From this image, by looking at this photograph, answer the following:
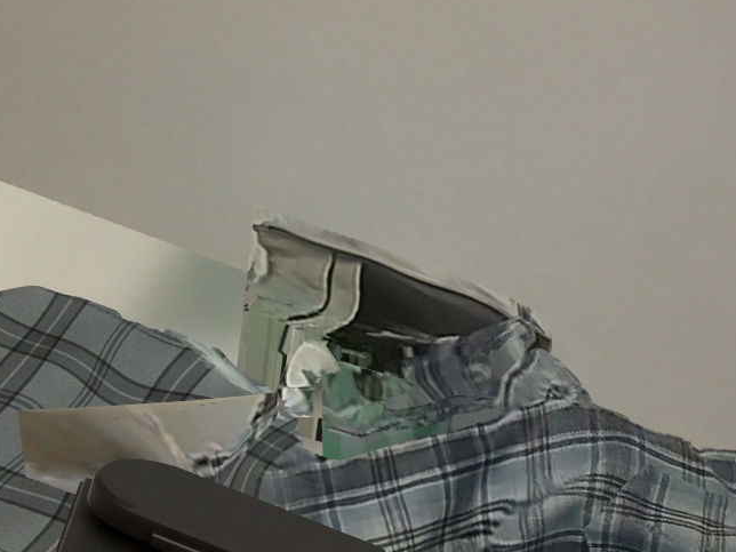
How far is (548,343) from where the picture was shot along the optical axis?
242.9 centimetres

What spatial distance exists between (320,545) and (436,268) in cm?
46.1

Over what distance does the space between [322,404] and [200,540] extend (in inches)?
15.92

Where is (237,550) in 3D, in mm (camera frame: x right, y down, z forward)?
(-71, 149, 1971)

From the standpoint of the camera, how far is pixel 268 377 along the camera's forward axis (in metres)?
2.495

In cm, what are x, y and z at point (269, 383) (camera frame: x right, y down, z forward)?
(-6.8, 7.4, 249.7)

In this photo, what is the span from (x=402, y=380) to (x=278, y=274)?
0.124 metres

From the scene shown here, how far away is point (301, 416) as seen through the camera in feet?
7.909

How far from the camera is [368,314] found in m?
2.446

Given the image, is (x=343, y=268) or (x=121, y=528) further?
(x=343, y=268)

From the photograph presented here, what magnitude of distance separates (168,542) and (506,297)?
20.32 inches

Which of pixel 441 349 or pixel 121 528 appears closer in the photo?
pixel 121 528

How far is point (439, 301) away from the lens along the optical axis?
7.957 ft

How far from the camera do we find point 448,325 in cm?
243.0

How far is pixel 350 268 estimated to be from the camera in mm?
2438

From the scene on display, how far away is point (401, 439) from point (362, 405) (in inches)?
1.40

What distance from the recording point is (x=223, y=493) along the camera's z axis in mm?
2036

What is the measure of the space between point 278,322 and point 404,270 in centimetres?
10.6

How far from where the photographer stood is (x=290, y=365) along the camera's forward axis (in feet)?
7.793

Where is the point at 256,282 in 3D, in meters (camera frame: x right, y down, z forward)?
(-0.076, 0.005, 2.471)

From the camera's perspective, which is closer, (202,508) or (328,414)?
(202,508)
